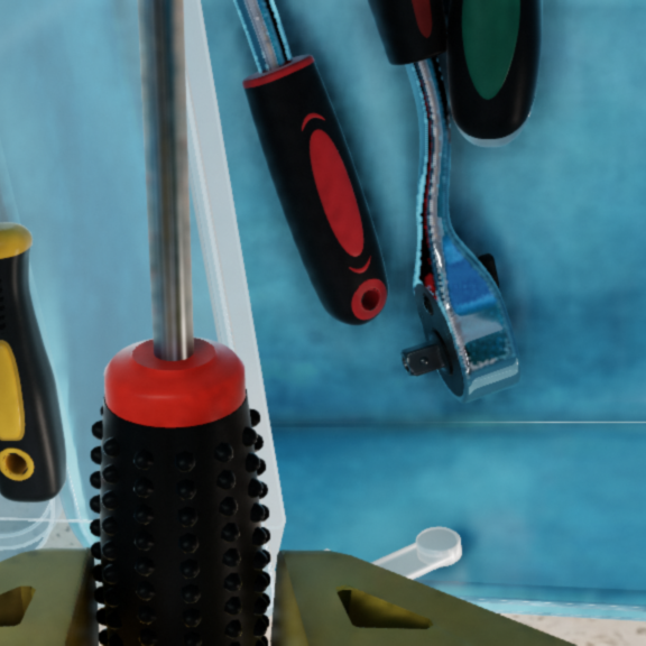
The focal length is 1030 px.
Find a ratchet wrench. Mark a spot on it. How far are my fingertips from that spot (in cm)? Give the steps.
Where the fingertips would meet: at (184, 594), depth ≈ 8.7 cm
Ratchet wrench: at (321, 146), depth ≈ 24.2 cm
Forward = object depth − fingertip depth = 24.2 − 8.7 = 15.5 cm
Right of the fingertips ≈ 3.2 cm
Down from the fingertips ≈ -6.5 cm
Distance = √(forward² + right² + down²) = √(15.5² + 3.2² + (-6.5)²) = 17.1 cm
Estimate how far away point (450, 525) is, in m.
0.240
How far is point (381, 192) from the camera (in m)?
0.261
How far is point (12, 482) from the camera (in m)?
0.220
